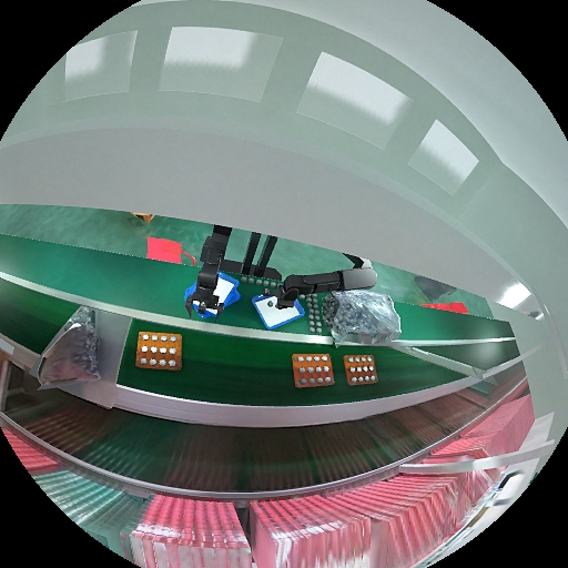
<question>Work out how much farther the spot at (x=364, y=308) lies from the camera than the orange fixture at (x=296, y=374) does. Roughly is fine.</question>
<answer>Around 0.17 m.</answer>
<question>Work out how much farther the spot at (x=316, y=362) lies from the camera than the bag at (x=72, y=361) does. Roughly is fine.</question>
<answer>Around 0.43 m.</answer>
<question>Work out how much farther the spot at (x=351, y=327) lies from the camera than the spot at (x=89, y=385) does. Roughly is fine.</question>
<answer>Around 0.48 m.</answer>
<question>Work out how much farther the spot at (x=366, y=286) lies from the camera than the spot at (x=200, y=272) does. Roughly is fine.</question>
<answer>Around 0.12 m.</answer>
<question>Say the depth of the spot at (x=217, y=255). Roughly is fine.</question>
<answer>Around 0.84 m.</answer>
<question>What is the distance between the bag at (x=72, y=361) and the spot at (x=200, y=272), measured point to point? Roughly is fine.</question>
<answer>Around 0.65 m.</answer>
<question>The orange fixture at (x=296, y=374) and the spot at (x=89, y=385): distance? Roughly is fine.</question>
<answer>Around 0.88 m.</answer>
